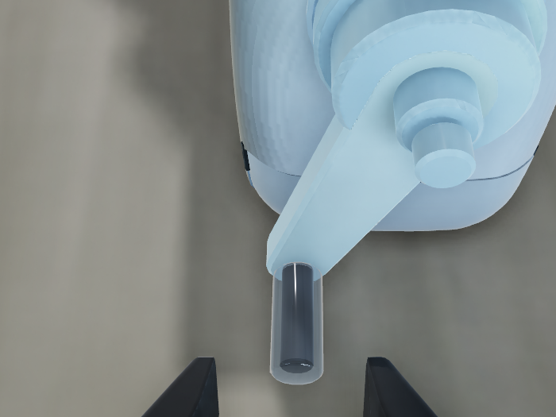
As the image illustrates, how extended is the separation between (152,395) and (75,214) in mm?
48

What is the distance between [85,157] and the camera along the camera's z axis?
17.5 centimetres

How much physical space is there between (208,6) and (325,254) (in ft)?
0.355

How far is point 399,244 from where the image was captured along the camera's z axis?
0.524 feet

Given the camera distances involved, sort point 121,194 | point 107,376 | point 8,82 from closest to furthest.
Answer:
point 107,376 < point 121,194 < point 8,82

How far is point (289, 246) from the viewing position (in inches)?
4.92

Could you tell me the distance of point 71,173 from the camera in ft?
0.566

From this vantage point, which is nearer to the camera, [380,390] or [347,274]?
[380,390]

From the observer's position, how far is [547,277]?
0.154 meters

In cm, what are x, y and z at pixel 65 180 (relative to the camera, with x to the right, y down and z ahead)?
(-5.0, -0.6, 17.1)

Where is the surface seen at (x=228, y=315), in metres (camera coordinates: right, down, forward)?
(-0.010, 0.022, 0.150)

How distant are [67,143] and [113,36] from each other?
40 millimetres

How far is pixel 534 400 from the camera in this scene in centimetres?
13.8

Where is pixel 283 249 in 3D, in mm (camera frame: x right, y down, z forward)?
(1, 7, 126)

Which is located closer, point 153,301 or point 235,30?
point 235,30

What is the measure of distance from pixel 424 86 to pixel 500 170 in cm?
5.2

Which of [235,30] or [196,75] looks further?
[196,75]

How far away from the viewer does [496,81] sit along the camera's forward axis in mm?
93

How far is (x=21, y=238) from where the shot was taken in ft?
0.530

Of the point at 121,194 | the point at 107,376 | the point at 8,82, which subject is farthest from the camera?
the point at 8,82

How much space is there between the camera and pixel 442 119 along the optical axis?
3.55 inches

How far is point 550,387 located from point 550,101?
5.5 centimetres

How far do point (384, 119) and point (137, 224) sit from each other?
0.080 meters
